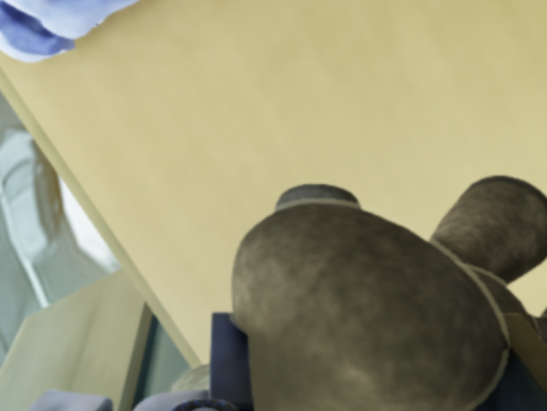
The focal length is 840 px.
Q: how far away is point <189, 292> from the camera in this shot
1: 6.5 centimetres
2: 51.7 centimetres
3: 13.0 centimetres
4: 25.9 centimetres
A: 2
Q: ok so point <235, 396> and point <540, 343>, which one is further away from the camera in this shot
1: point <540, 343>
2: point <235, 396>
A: 1
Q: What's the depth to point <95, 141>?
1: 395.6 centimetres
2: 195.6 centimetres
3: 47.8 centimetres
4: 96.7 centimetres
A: 3
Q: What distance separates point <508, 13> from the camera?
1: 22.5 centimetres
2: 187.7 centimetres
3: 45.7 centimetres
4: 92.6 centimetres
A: 3
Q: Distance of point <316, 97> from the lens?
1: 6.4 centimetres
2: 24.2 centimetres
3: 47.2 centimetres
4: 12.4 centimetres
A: 3
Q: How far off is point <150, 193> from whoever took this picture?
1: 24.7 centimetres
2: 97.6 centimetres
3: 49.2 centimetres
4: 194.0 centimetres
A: 3
